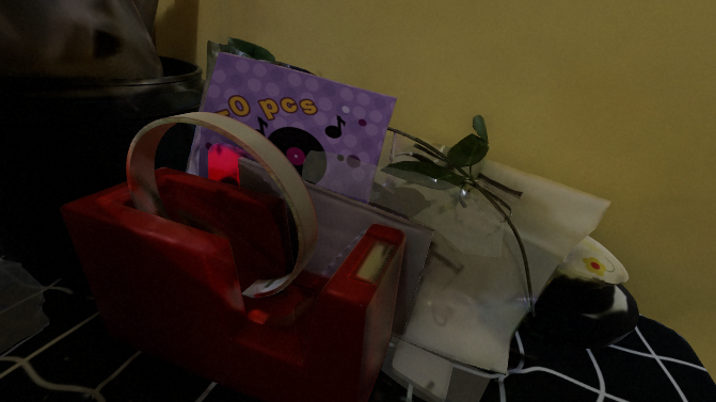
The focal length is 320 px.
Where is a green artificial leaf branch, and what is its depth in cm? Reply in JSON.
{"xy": [458, 156], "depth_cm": 18.7}
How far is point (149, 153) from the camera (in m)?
0.14
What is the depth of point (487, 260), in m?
0.18
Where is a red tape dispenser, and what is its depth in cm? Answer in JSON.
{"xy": [232, 238], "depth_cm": 15.8}
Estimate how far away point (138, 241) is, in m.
0.12
